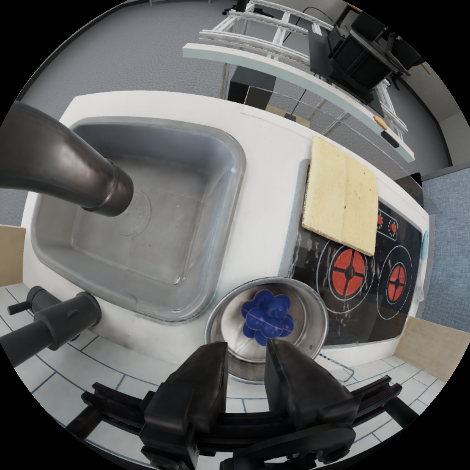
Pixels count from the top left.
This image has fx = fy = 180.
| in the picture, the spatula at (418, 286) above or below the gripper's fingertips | Above |
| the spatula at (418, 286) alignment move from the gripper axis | 31.9 centimetres to the right, then 2.2 centimetres down |
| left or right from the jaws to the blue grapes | Right |
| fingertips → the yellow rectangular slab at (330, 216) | 14.1 centimetres |
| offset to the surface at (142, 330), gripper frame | 9.0 centimetres to the left, then 2.5 centimetres down, then 6.8 centimetres forward |
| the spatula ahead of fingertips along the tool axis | 11.6 centimetres |
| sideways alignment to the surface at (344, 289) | 11.1 centimetres to the right |
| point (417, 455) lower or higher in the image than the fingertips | Lower |
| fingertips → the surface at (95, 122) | 25.3 centimetres |
